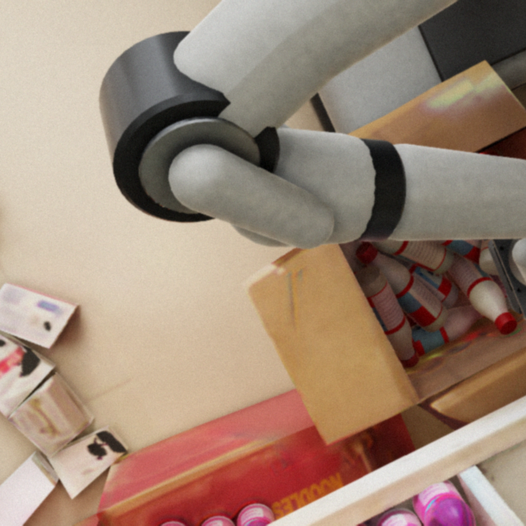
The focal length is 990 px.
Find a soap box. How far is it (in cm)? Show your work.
Position in the image: (5, 316)
Endpoints: (21, 338), (39, 291)
Span in the image = √((39 − 21)² + (338 − 291)²) = 50 px
True span ≈ 6.6 cm
Depth = focal length × true span / span in the image = 990 × 6.6 / 50 = 130.7 cm
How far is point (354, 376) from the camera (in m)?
1.10
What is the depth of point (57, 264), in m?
1.33
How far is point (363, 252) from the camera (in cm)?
118.5
